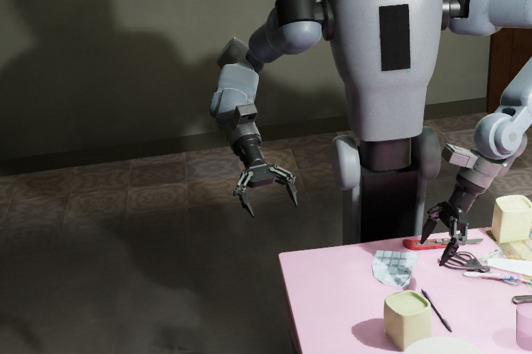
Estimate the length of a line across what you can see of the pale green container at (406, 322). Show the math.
Real span ≈ 10.1 cm
Opposite edges: (383, 322), (431, 318)
Span in the image = √((431 - 383)² + (322 - 318)²) = 48 px
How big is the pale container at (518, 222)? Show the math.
Real span ≈ 12.0 cm
Opposite edges: (509, 242), (515, 195)
Span in the image = √((515 - 509)² + (242 - 195)²) = 47 px
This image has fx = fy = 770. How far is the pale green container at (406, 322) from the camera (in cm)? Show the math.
Depth = focal length × real span / span in the image = 770 × 10.1 / 48 = 162.0 cm
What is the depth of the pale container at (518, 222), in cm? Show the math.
Depth = focal length × real span / span in the image = 770 × 12.0 / 47 = 196.6 cm
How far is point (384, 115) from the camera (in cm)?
187.5
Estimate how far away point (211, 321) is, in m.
2.905
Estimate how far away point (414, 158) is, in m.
2.048
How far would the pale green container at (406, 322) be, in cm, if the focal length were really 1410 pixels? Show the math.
Depth = focal length × real span / span in the image = 1410 × 10.1 / 48 = 296.7 cm
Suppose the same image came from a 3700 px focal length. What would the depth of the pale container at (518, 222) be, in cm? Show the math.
Depth = focal length × real span / span in the image = 3700 × 12.0 / 47 = 944.7 cm
